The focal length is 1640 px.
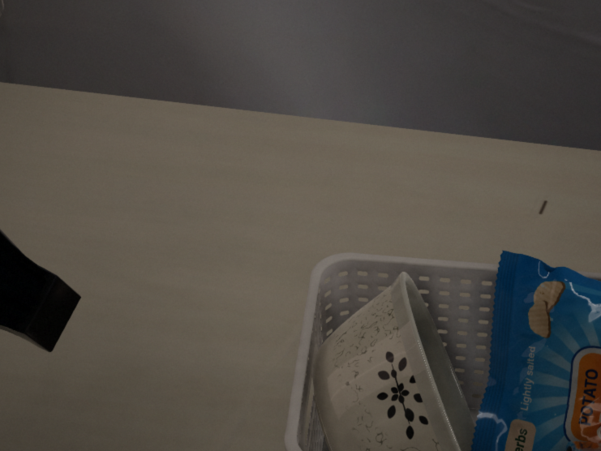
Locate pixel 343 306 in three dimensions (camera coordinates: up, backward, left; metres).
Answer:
(-0.039, -0.801, -0.021)

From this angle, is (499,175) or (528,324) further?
(499,175)

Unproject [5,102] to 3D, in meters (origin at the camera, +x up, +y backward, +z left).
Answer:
(0.079, -1.052, 0.189)

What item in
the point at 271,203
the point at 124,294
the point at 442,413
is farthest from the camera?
the point at 271,203

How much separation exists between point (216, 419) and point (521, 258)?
17.5 centimetres

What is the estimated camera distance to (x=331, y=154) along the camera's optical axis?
3.330ft

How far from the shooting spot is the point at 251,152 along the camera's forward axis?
101.5cm

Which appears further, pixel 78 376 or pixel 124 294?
pixel 124 294

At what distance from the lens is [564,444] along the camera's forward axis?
76.0cm

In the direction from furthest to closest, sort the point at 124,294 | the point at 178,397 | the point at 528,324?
the point at 124,294, the point at 178,397, the point at 528,324

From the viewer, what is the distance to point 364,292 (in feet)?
2.617

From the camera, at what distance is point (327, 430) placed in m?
0.717

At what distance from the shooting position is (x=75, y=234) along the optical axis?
0.944m

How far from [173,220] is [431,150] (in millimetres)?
174

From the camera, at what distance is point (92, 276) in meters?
0.914

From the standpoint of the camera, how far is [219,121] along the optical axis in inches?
41.00

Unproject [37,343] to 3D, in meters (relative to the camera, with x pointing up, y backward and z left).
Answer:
(-0.036, -0.497, 0.079)

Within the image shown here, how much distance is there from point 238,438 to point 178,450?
0.102 ft

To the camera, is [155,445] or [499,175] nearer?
[155,445]

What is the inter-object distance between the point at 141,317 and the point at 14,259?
385 millimetres

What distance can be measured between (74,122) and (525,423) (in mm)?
396

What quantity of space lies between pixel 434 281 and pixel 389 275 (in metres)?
0.022

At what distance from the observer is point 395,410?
0.696 m
